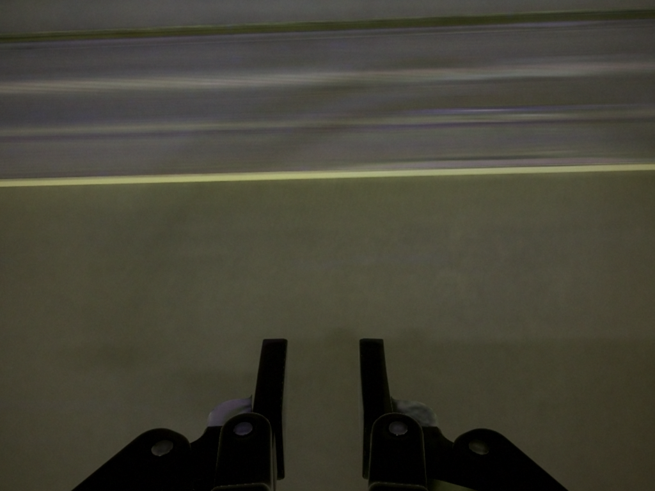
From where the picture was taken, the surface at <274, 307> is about 27.5 cm away.
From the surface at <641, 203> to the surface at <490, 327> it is 8.9 cm.
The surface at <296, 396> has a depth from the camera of 27.5 cm.
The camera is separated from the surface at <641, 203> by 26.6 cm.
